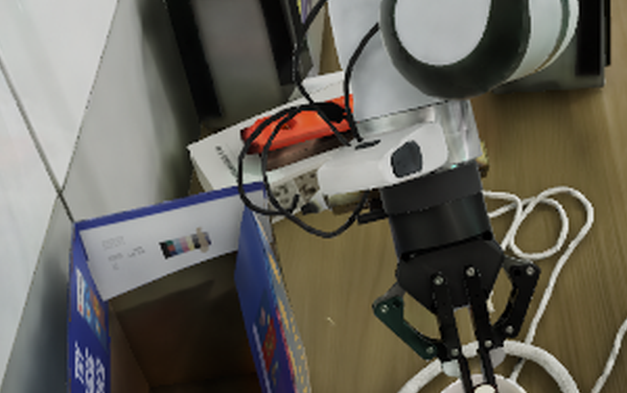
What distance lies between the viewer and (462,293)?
2.969 feet

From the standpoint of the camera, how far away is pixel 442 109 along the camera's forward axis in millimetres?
865

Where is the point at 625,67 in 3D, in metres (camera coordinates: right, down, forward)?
(0.375, -0.155, 1.431)

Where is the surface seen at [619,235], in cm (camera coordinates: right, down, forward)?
(32.1, 4.0, 124.5)

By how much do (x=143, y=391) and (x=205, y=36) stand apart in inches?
16.59

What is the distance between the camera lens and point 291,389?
2.953ft

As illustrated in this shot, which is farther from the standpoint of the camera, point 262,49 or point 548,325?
point 262,49

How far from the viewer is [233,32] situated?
1.375m

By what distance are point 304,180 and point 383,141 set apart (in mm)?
475

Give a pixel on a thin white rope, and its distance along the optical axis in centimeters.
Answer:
(508, 239), 125.6 centimeters

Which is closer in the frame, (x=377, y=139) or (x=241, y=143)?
(x=377, y=139)

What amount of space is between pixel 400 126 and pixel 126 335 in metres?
0.415

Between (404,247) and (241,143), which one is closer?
(404,247)

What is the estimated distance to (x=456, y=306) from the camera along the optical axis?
906mm

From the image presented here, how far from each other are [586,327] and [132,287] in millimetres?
439

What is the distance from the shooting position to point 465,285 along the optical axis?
2.967 ft

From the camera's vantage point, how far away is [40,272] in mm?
1039

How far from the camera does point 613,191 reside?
129.1 centimetres
